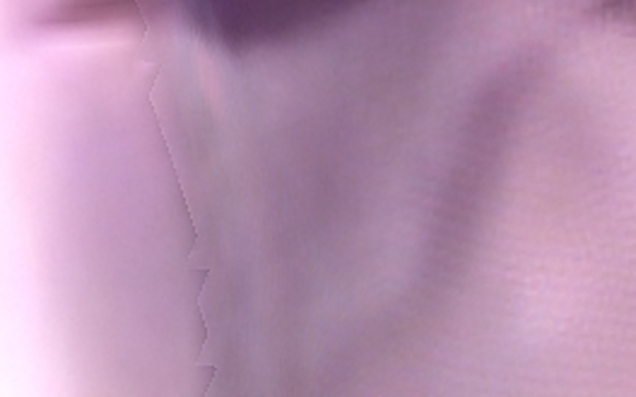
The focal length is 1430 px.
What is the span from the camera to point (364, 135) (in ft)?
1.216

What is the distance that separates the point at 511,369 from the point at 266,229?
0.137 m

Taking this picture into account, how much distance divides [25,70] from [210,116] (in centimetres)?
4.4

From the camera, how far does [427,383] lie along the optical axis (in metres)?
0.422

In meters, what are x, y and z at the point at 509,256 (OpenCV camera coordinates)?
(0.056, 0.017, 0.417)

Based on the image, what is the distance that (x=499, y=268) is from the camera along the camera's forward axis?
41.7cm

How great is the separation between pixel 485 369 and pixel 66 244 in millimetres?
195

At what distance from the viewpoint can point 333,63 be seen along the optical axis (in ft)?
1.197

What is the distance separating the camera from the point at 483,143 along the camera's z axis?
0.398 m

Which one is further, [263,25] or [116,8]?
[263,25]

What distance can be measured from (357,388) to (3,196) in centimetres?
15.8

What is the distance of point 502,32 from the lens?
0.396m

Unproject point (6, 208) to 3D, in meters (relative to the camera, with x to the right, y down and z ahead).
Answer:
(-0.058, 0.002, 0.267)

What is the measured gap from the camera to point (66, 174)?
0.864ft

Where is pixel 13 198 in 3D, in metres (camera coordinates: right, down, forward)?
(-0.057, 0.000, 0.266)

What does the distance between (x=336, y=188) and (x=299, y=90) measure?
0.091 ft

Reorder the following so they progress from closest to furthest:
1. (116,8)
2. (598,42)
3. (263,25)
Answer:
(116,8)
(263,25)
(598,42)

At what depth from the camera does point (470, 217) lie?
1.326 feet

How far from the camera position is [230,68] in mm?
318

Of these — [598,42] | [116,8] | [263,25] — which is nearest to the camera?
[116,8]
